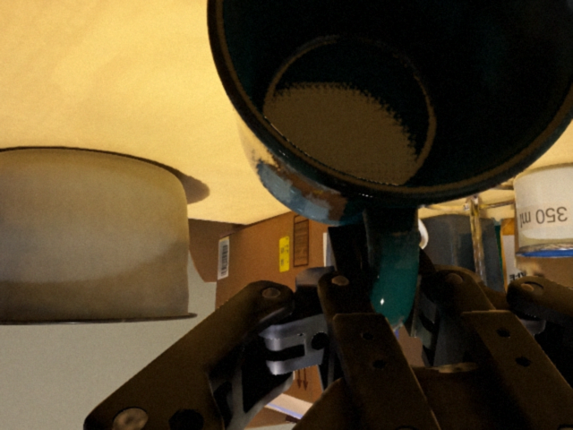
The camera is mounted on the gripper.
Input: Work out how far the spot at [241, 410] is from the camera's viewpoint.
Output: That's 109mm.
Input: Distance of the spot at [293, 197] from camera < 100mm? Return a boolean.
Output: false
Input: The spot at [31, 225] or the spot at [521, 329]: which one is nearer the camera?
Output: The spot at [521, 329], by the look of it.
Input: Give me the direct distance from the spot at [293, 197] to the spot at [521, 329].
Output: Roughly 92mm in a straight line.
Input: depth from camera for the spot at [229, 63]
Output: Close to 121mm.
Input: Which of these is closer to the viewer: the spot at [375, 118] or the spot at [81, 317]?
Output: The spot at [375, 118] sits closer.
